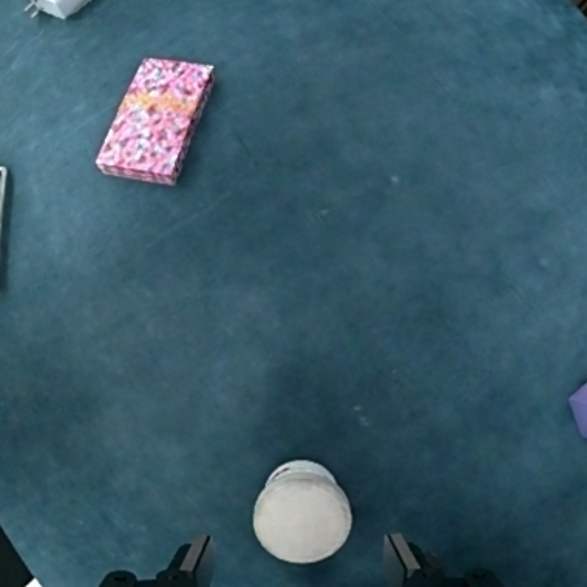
the point at x=277, y=530 ↔ the pink patterned card deck seen at x=169, y=88 distance:
11.7 inches
nearer to lens (the point at x=169, y=584 / the point at x=277, y=530):
the point at x=169, y=584
the point at x=275, y=539 / the point at x=485, y=575 distance:
4.9 inches
the pink patterned card deck seen at x=169, y=88 distance from lens:
10.9 inches
